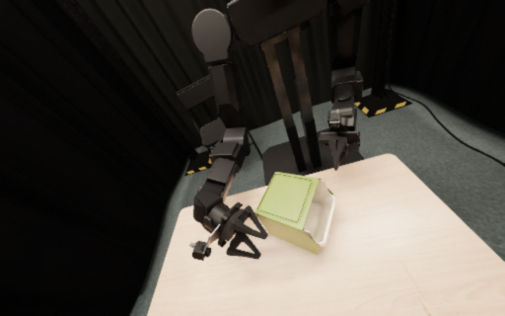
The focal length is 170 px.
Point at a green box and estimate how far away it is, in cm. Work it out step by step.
Position in the image: (308, 203)
Edge pixels: (264, 193), (331, 222)
Apparent size = sqrt((331 - 264)**2 + (222 - 193)**2) = 73 px
Physical size ~ 17.2 cm
Distance from the camera = focal length * physical size / apparent size = 170 * 17.2 / 73 = 40.1 cm
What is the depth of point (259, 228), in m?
0.373
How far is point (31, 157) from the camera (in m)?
0.944
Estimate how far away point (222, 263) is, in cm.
48.7
